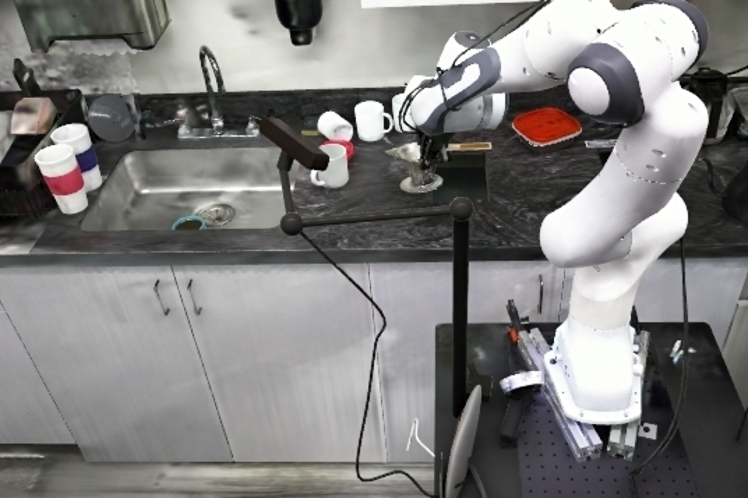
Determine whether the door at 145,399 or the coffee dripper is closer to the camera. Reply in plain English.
the coffee dripper
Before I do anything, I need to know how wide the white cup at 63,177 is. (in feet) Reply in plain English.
Close to 0.3 ft.
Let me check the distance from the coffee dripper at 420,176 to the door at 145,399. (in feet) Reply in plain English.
Best guess: 3.5 ft.
